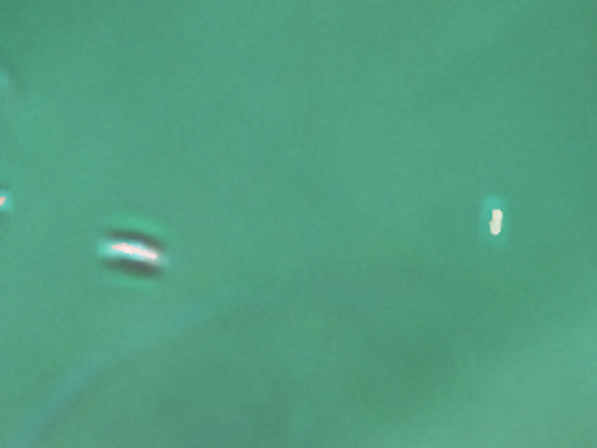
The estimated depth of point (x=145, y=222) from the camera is 19 cm.
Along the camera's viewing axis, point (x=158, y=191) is 19 cm out.
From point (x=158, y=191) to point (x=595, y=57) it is 7 cm.
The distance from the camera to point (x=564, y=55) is 19 cm.
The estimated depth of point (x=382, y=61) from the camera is 19 cm.
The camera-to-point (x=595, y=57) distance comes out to 19 cm.
